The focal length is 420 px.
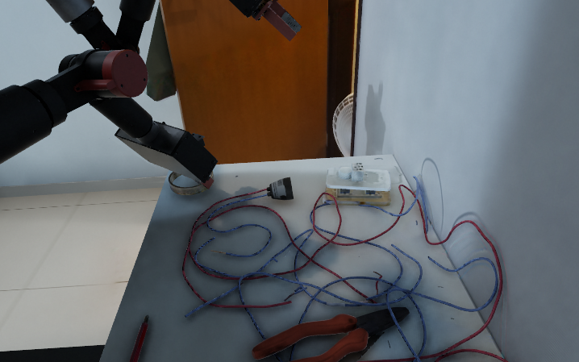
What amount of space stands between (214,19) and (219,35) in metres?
0.061

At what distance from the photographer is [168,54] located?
1.538 m

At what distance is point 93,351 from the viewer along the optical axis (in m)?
1.043

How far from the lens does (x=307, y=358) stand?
455mm

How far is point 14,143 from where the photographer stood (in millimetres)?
399

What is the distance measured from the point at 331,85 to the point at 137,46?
121.5 centimetres

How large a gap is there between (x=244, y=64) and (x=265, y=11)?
92.4 cm

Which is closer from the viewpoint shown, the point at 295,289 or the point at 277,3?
the point at 295,289

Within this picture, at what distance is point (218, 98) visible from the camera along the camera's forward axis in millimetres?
1682

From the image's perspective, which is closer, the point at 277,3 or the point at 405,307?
the point at 405,307

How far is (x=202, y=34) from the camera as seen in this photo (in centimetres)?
153.4

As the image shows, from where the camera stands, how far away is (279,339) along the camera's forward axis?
0.478 metres

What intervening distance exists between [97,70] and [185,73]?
114.8 centimetres

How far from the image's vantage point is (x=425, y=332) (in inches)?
19.28

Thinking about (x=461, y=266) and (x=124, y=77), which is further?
(x=461, y=266)

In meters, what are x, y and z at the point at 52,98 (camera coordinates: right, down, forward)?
(-0.246, -0.085, 0.432)

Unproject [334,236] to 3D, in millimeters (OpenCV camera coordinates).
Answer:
(68, 85, 641)
